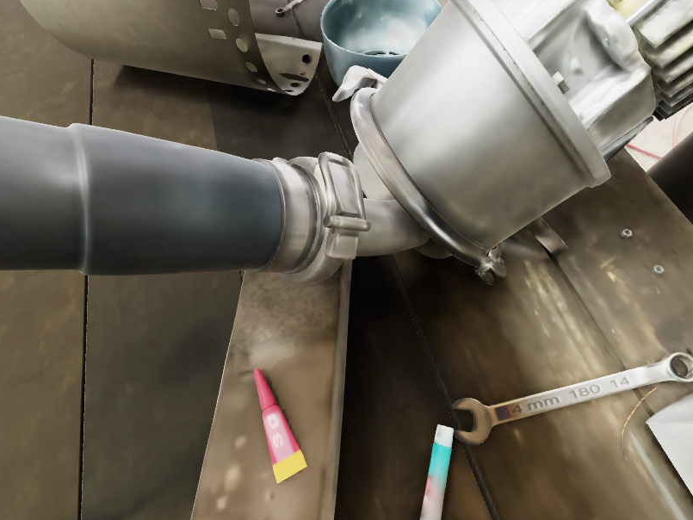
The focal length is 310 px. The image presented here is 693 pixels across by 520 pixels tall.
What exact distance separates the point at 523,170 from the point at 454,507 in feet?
0.789

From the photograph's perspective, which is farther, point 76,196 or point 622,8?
point 622,8

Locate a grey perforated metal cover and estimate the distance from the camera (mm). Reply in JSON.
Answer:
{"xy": [93, 18], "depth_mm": 355}

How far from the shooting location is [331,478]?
19.4 centimetres

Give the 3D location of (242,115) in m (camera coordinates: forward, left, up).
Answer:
(0.414, 0.127, 0.179)

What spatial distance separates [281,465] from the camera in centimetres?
17.3

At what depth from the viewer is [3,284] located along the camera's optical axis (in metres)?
0.336

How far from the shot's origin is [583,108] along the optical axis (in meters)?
0.160

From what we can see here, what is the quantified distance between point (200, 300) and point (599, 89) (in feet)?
1.101

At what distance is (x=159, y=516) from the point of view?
9.02 inches

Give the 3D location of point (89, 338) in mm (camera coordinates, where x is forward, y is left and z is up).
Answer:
(300, 235, -75)

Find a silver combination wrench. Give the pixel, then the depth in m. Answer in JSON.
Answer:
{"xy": [565, 399], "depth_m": 0.229}

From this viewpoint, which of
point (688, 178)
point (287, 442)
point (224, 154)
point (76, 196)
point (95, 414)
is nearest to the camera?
point (76, 196)

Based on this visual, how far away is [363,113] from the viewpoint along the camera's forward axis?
0.698 ft

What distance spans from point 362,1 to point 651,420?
0.526 m

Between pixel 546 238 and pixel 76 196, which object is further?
pixel 546 238

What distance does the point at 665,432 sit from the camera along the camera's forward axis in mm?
189

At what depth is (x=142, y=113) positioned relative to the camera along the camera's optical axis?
1.420 ft

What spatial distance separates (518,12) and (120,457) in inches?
15.92
